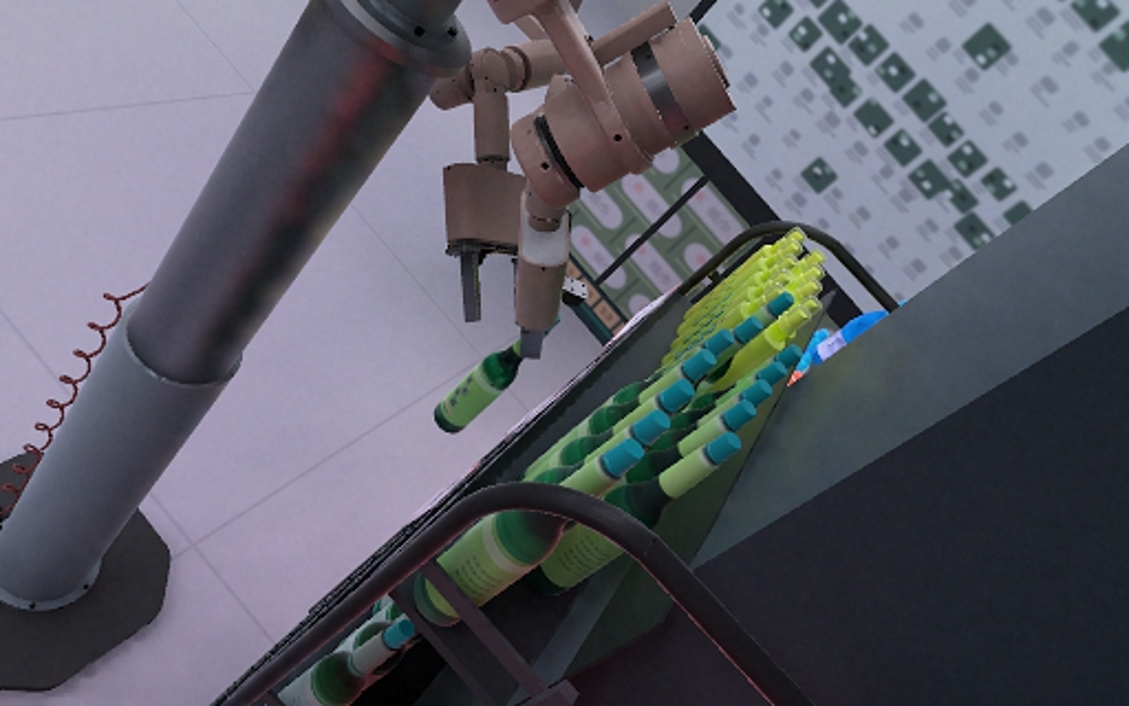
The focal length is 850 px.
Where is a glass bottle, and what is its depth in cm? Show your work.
Location: (342, 667)
Edge pixels: (338, 650), (365, 685)
Span in pixels = sqrt((365 - 338)^2 + (685 - 650)^2) = 44 px
Real span ≈ 4.0 cm
Depth = focal length * real span / span in pixels = 850 * 4.0 / 44 = 77.3 cm
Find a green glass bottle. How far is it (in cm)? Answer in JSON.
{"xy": [468, 411], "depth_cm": 112.0}
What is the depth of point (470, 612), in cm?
63.7
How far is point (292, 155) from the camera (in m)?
0.959
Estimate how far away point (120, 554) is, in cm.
179.3
